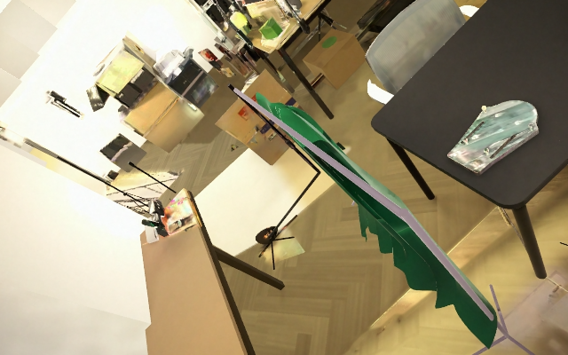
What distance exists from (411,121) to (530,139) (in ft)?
1.347

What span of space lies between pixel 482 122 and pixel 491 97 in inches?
4.77

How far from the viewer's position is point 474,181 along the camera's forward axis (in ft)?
3.463

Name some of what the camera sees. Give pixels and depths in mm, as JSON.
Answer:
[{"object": "pale green slab", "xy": [499, 138], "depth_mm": 1056}]

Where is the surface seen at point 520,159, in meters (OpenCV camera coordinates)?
(0.709, -0.055, 1.006)

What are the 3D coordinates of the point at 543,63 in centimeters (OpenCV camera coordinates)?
(86.5, -38.0, 111.8)

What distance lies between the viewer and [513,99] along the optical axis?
1117mm

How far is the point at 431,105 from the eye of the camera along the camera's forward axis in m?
1.311

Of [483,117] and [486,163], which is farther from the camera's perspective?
[483,117]

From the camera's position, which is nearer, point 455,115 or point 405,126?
point 455,115

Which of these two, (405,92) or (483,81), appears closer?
(483,81)

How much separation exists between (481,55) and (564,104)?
38.2 centimetres

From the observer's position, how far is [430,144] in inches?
48.11

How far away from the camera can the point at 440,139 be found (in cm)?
120.7

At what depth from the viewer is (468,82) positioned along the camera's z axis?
49.73 inches

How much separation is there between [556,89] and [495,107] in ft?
0.553

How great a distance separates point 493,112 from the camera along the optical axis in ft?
3.654

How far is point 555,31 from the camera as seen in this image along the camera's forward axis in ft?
3.783
